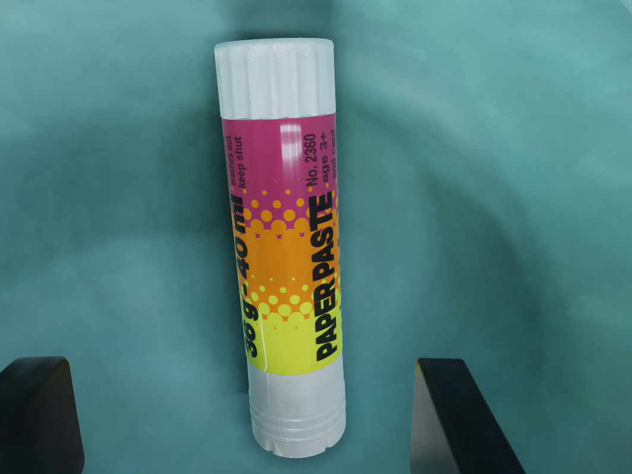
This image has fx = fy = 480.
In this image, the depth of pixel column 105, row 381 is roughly 5.9 inches.
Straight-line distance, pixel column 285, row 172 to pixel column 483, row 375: 3.6 inches.
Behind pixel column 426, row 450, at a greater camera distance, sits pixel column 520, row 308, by 3.1 inches.
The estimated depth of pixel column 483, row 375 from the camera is 5.9 inches.
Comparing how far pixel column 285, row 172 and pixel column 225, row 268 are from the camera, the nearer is pixel column 285, row 172.
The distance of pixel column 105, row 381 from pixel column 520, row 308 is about 5.1 inches.
